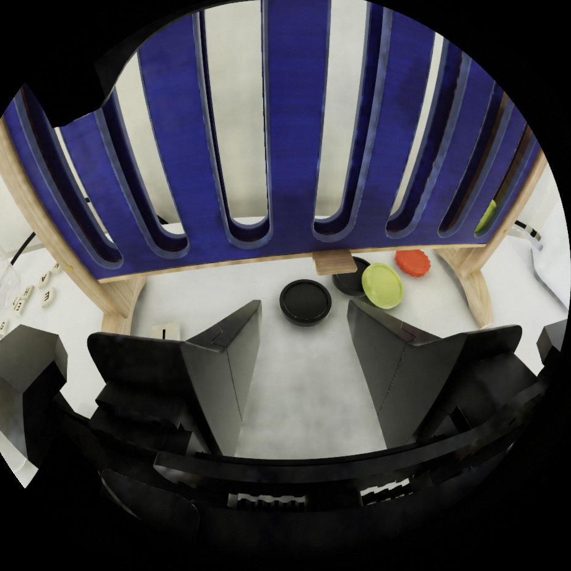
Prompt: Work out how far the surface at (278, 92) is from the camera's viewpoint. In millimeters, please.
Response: Roughly 48 mm

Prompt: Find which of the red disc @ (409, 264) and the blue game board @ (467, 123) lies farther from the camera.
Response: The red disc

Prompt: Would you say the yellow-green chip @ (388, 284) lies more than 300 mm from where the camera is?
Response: No

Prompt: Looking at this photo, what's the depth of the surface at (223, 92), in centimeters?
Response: Roughly 15.0 cm

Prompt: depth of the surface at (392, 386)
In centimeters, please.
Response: Roughly 6.6 cm

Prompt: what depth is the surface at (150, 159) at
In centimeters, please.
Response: Roughly 19.8 cm

